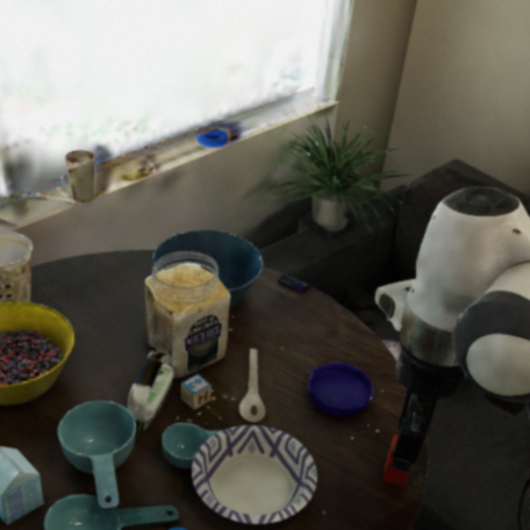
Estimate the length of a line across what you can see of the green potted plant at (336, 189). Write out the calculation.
Actual size ≈ 28.0 cm
Endpoints: (324, 226), (357, 133)
Size in pixels = √((357 - 324)² + (226 - 133)²) = 99 px
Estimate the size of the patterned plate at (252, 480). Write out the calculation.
Actual size ≈ 15.2 cm
Endpoints: (192, 474), (317, 474)
Size in pixels = 317 - 192 = 125 px
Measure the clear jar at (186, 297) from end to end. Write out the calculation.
Actual size ≈ 17.4 cm
Endpoints: (186, 251), (188, 374)
Size in pixels = √((188 - 186)² + (374 - 251)²) = 123 px
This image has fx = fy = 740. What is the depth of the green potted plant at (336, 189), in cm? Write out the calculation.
Depth = focal length · actual size / size in pixels = 740 · 28.0 / 99 = 209.3 cm
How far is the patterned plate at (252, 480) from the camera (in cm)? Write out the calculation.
Depth = focal length · actual size / size in pixels = 740 · 15.2 / 125 = 90.0 cm
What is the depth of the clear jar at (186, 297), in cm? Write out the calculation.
Depth = focal length · actual size / size in pixels = 740 · 17.4 / 123 = 104.7 cm
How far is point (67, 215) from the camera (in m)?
1.766
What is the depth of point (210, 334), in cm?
104.1
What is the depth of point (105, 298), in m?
1.185
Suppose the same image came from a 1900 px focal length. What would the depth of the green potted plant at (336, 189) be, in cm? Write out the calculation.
Depth = focal length · actual size / size in pixels = 1900 · 28.0 / 99 = 537.4 cm
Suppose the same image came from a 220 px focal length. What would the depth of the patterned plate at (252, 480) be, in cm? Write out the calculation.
Depth = focal length · actual size / size in pixels = 220 · 15.2 / 125 = 26.8 cm
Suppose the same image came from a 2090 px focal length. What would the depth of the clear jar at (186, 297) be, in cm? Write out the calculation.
Depth = focal length · actual size / size in pixels = 2090 · 17.4 / 123 = 295.7 cm
